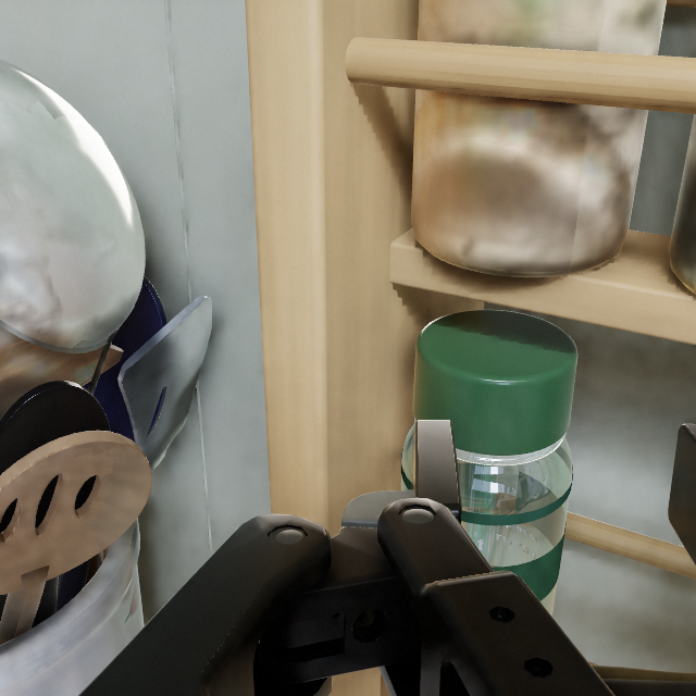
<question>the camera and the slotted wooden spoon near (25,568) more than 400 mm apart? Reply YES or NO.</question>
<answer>NO.</answer>
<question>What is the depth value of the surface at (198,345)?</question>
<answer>299 mm.</answer>
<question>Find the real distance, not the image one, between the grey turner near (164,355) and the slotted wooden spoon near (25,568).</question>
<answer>79 mm.</answer>
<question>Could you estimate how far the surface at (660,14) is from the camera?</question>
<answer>145 mm.</answer>
